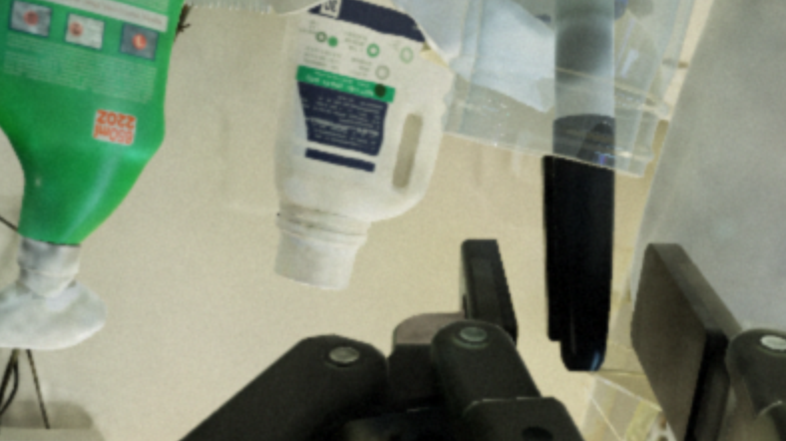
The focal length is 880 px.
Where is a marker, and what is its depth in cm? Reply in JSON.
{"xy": [591, 244], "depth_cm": 16.6}
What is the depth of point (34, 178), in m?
0.478
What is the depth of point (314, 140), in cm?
63.9
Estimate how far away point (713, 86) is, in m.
0.345
